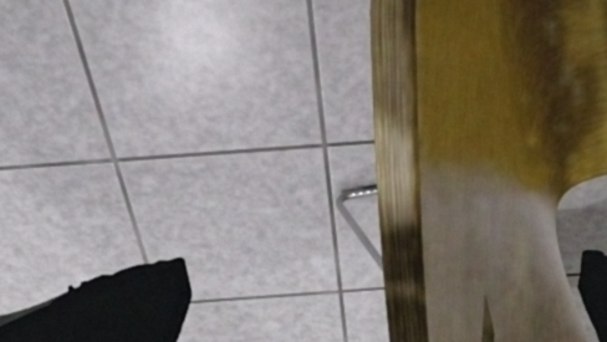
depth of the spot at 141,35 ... 1.08 meters
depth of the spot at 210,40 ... 1.08 meters
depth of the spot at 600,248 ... 1.29 meters
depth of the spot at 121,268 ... 1.33 meters
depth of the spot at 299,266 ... 1.33 meters
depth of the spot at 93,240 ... 1.30 meters
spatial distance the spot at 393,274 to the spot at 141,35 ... 0.95 meters
